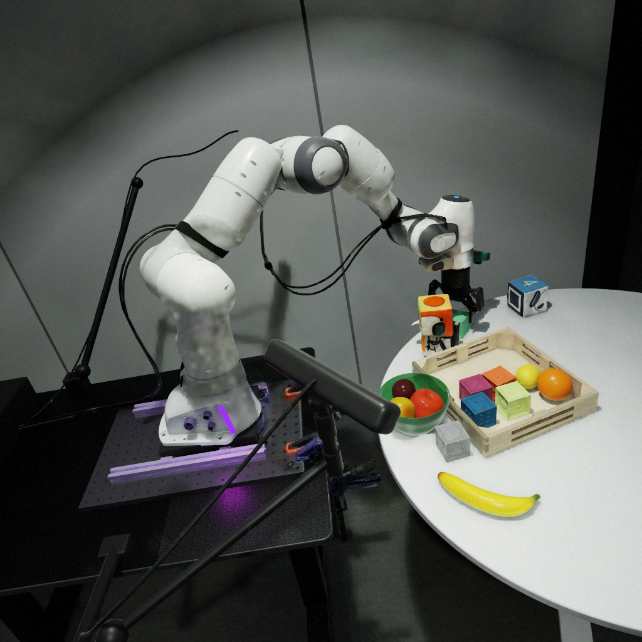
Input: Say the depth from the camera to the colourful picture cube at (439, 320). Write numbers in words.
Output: One hundred twenty-five centimetres.
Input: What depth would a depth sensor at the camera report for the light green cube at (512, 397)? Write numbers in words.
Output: One hundred ten centimetres.
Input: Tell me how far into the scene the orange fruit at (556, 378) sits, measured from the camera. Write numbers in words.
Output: One hundred ten centimetres.
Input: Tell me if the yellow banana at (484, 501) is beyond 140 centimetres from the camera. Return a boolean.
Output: False
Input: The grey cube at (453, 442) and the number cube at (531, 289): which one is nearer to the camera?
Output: The grey cube.
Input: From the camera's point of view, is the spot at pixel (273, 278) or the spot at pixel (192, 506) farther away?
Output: The spot at pixel (273, 278).
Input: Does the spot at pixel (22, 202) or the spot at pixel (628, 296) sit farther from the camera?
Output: The spot at pixel (22, 202).
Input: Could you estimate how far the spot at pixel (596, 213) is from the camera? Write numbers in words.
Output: One hundred ninety-eight centimetres.
